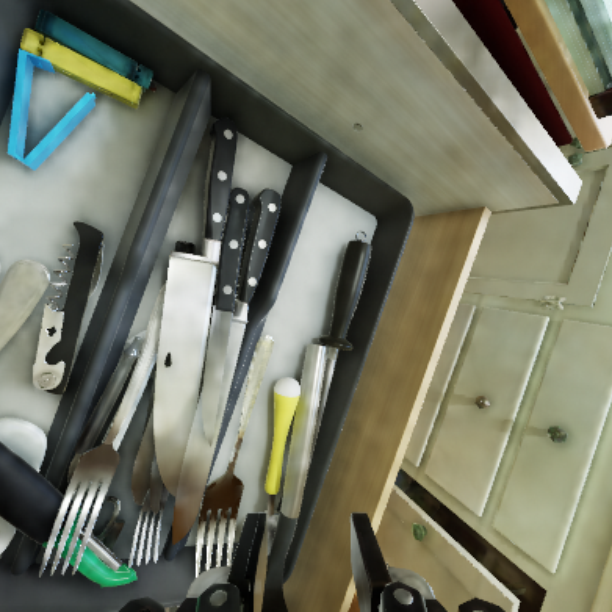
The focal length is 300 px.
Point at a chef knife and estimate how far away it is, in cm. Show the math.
Location: (188, 285)
Opposite edges: (164, 301), (211, 308)
Apparent size = √((211 - 164)² + (308 - 301)²) = 48 px
Actual size ≈ 3.6 cm
Depth = focal length × actual size / apparent size = 300 × 3.6 / 48 = 22.5 cm
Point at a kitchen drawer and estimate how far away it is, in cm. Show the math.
Location: (545, 509)
Opposite edges: (522, 550), (598, 324)
Apparent size = √((598 - 522)² + (550 - 324)²) = 238 px
Actual size ≈ 46.0 cm
Depth = focal length × actual size / apparent size = 300 × 46.0 / 238 = 58.0 cm
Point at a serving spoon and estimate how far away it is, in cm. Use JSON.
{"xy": [18, 280], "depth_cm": 20.1}
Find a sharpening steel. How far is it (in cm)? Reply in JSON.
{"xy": [345, 312], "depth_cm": 29.9}
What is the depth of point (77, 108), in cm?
19.6
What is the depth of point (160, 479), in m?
0.247
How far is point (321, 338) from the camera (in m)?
0.300
